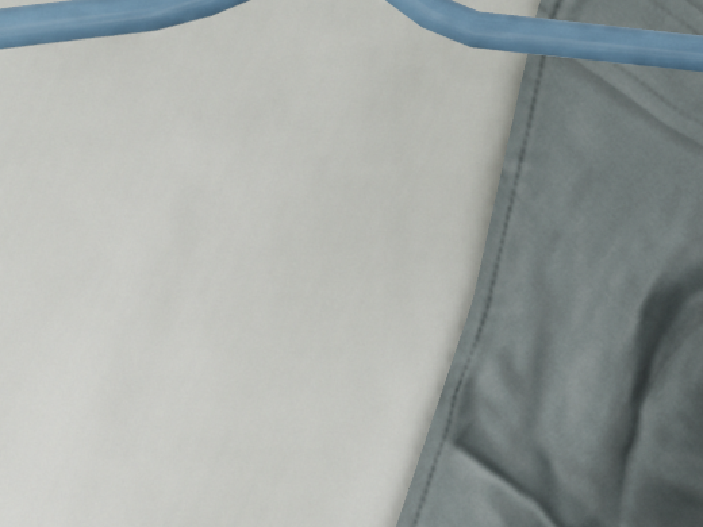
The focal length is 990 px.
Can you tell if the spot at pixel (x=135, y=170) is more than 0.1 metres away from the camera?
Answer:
Yes
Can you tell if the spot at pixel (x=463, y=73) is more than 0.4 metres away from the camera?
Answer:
No
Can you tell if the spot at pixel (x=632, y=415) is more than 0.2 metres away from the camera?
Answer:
Yes
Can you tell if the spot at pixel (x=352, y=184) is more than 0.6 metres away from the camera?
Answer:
No
